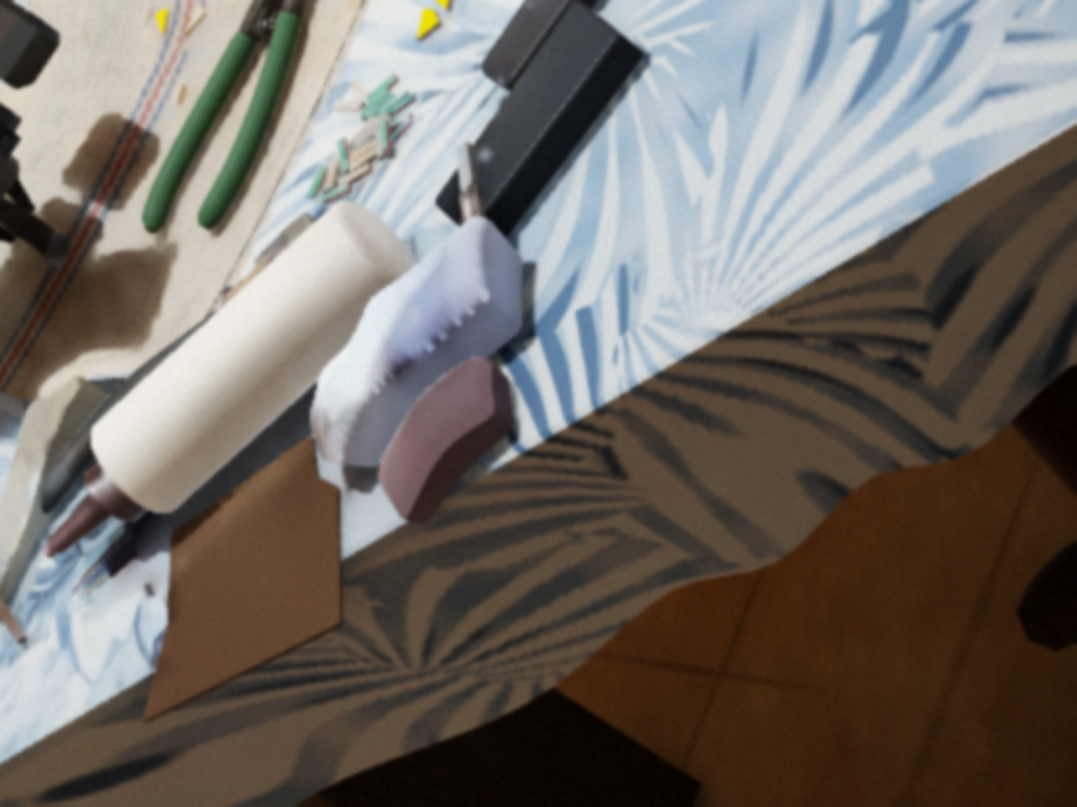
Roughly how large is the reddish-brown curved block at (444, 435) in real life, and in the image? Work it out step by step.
Physical span ≈ 8.3 cm
Endpoints: (387, 498), (503, 372)
Span in pixels = √((503 - 387)² + (498 - 372)²) = 171 px
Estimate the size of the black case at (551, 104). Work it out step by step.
Physical span ≈ 10.6 cm
Endpoints: (482, 197), (611, 25)
Span in pixels = √((611 - 482)² + (197 - 25)²) = 215 px
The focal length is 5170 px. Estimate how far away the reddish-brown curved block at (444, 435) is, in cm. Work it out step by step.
Distance from the camera = focal length · physical span / span in pixels = 5170 · 8.3 / 171 = 250.9 cm
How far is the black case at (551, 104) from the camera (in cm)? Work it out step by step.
Distance from the camera = focal length · physical span / span in pixels = 5170 · 10.6 / 215 = 254.9 cm
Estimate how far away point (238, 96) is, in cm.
279.1
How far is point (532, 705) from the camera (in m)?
3.323
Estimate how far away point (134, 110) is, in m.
2.849
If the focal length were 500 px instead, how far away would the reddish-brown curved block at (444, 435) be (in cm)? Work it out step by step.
Distance from the camera = focal length · physical span / span in pixels = 500 · 8.3 / 171 = 24.3 cm
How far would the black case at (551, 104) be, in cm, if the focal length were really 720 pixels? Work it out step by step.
Distance from the camera = focal length · physical span / span in pixels = 720 · 10.6 / 215 = 35.5 cm
